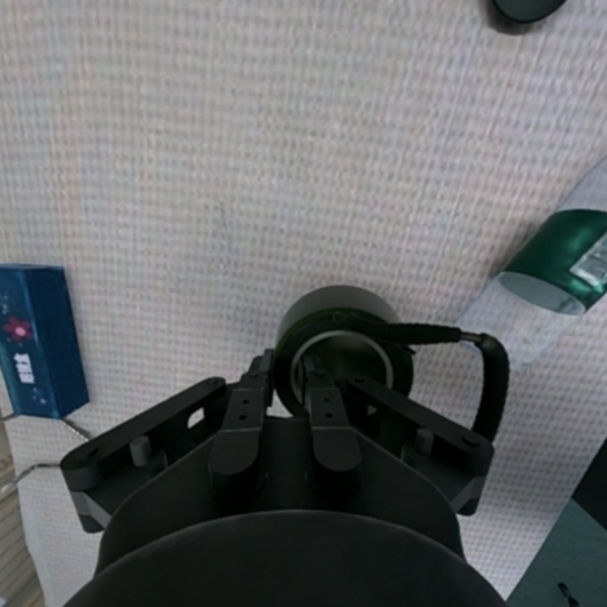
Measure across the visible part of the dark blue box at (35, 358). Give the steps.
Physical span ≈ 16.8 cm
Edges: (15, 263), (49, 418)
Span in pixels = √((49 − 15)² + (418 − 263)²) = 159 px
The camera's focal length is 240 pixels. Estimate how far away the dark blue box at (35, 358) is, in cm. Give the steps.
Depth = focal length × physical span ÷ span in pixels = 240 × 16.8 ÷ 159 = 25.4 cm
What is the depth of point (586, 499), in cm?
35.6
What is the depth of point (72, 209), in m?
0.24
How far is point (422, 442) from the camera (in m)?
0.08
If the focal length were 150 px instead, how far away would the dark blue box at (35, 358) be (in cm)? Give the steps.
Depth = focal length × physical span ÷ span in pixels = 150 × 16.8 ÷ 159 = 15.8 cm
